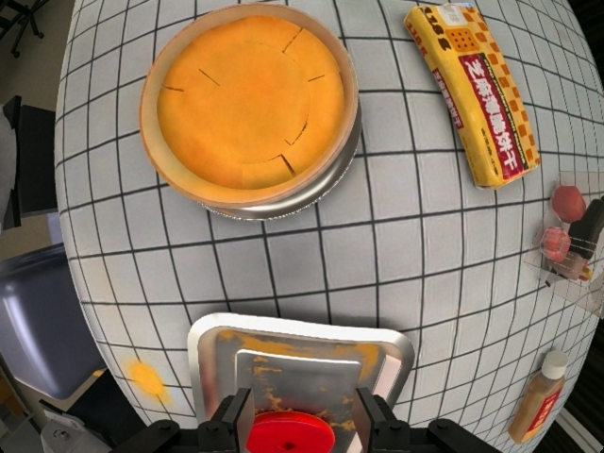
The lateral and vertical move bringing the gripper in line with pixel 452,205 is twelve centimetres right and twelve centimetres up.
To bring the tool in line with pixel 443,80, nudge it right.
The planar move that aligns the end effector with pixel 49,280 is thirty-eight centimetres left and three centimetres up.
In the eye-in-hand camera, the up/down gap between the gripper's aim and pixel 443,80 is twenty-one centimetres up.
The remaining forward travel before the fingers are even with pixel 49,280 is thirteen centimetres.
